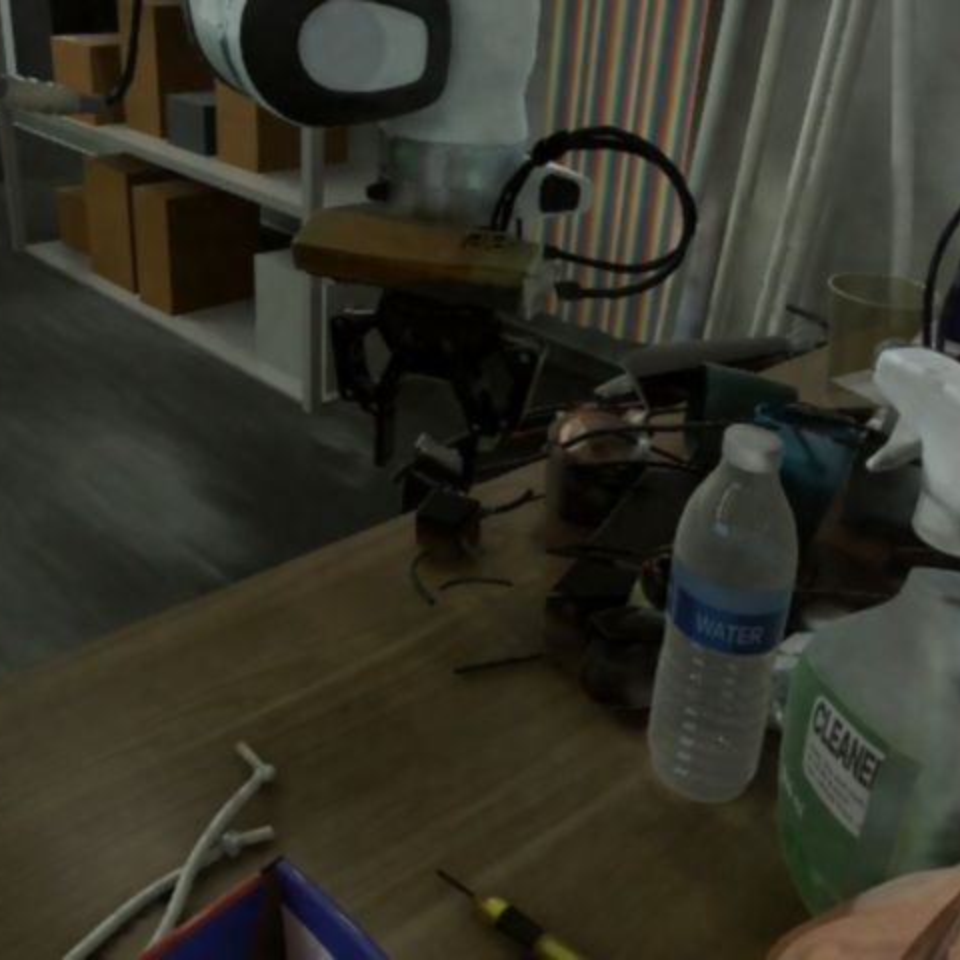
[INFO] the water bottle located at 719,601 span across (inches): 2
[INFO] camera range to the water bottle located at 719,601 (inches): 21
